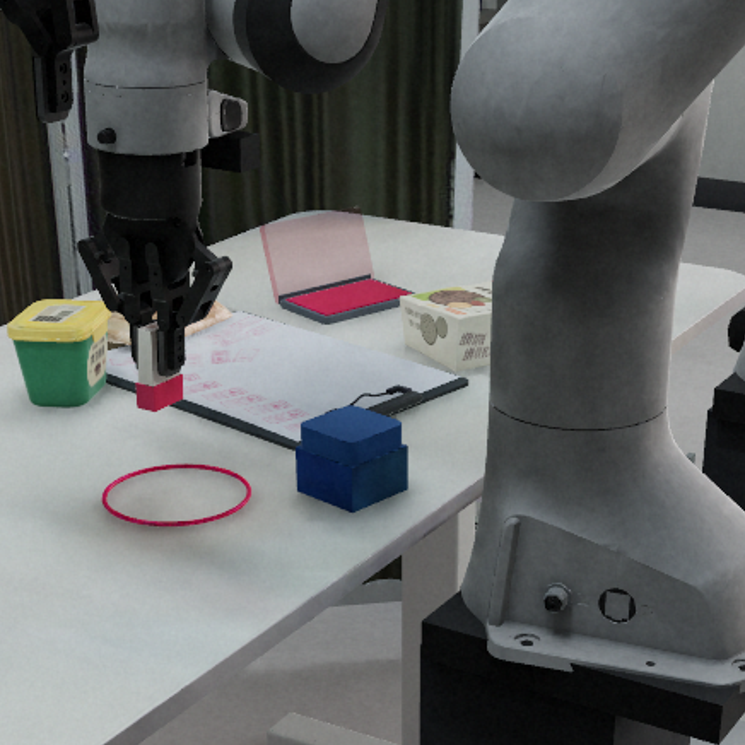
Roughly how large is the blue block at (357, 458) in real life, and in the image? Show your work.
True size ≈ 8.7 cm
Edge pixels: (295, 458), (407, 458)
Size in pixels = 407 - 295 = 112 px
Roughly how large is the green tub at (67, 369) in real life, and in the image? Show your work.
True size ≈ 7.7 cm
Edge pixels: (22, 376), (105, 368)
Size in pixels = sqrt((105 - 22)^2 + (376 - 368)^2) = 83 px
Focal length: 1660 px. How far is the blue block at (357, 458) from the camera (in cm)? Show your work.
Distance = focal length * true size / size in pixels = 1660 * 8.7 / 112 = 128.9 cm
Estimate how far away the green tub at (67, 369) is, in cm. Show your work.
Distance = focal length * true size / size in pixels = 1660 * 7.7 / 83 = 154.0 cm
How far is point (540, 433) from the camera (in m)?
0.99
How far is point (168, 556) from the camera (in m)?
1.19
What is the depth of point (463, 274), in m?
1.83
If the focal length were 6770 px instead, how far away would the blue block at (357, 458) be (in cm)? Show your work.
Distance = focal length * true size / size in pixels = 6770 * 8.7 / 112 = 525.9 cm
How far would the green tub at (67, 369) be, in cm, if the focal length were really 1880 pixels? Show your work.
Distance = focal length * true size / size in pixels = 1880 * 7.7 / 83 = 174.4 cm
